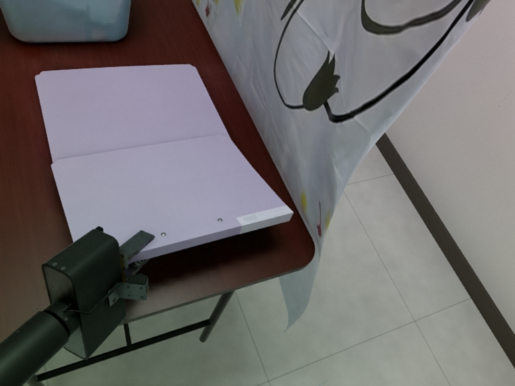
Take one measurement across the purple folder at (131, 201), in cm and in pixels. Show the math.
Real size ≈ 31.6 cm
Edge pixels: (66, 219), (253, 168)
Size in pixels = √((253 − 66)² + (219 − 168)²) = 194 px
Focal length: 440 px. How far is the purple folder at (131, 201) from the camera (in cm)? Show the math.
Depth = focal length × real size / size in pixels = 440 × 31.6 / 194 = 71.7 cm
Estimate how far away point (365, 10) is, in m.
0.521
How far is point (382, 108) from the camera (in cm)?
54.5
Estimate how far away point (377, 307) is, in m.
1.604
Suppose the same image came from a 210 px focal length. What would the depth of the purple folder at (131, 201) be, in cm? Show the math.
Depth = focal length × real size / size in pixels = 210 × 31.6 / 194 = 34.2 cm
